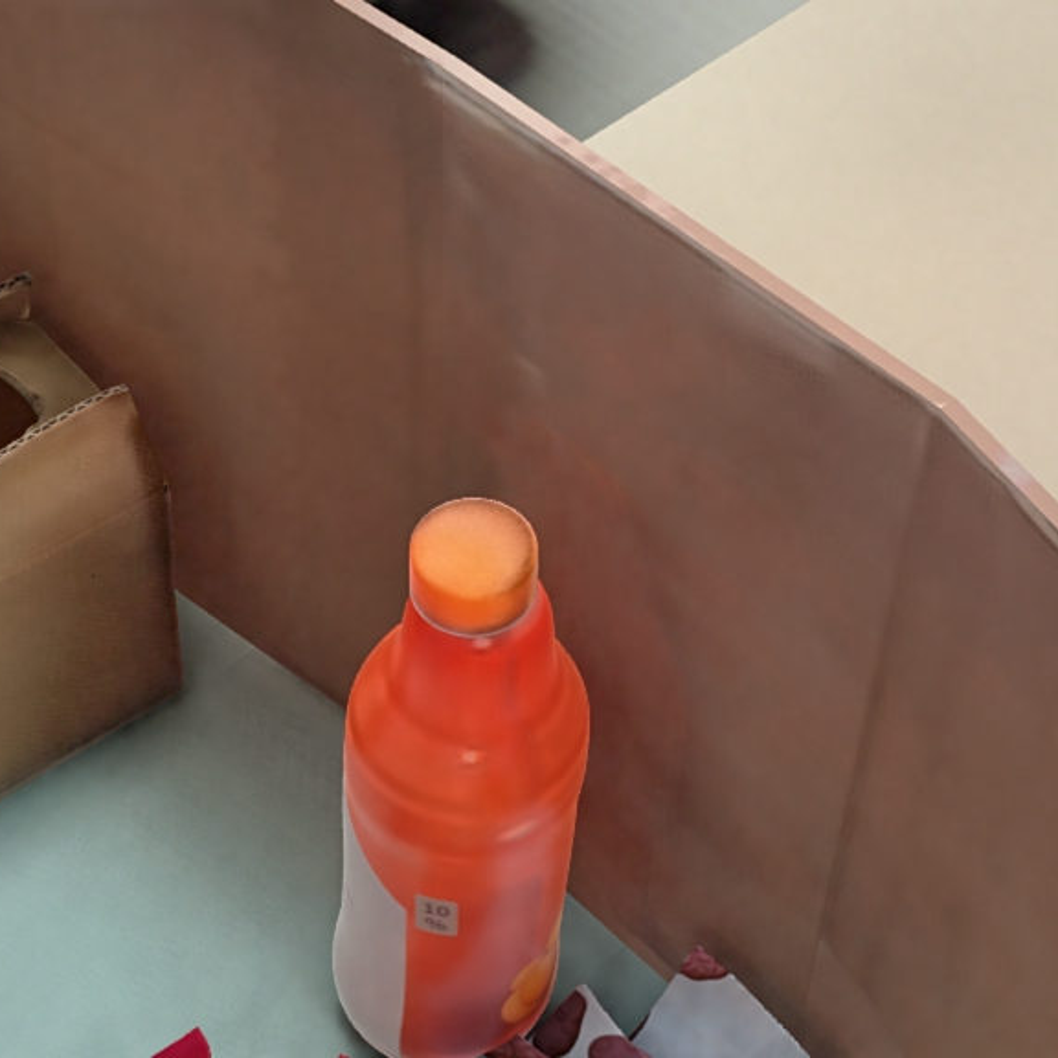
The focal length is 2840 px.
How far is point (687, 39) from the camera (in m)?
2.28
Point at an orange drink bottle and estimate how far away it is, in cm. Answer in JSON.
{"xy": [439, 831], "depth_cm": 100.4}
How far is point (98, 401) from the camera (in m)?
1.11
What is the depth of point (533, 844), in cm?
102.0
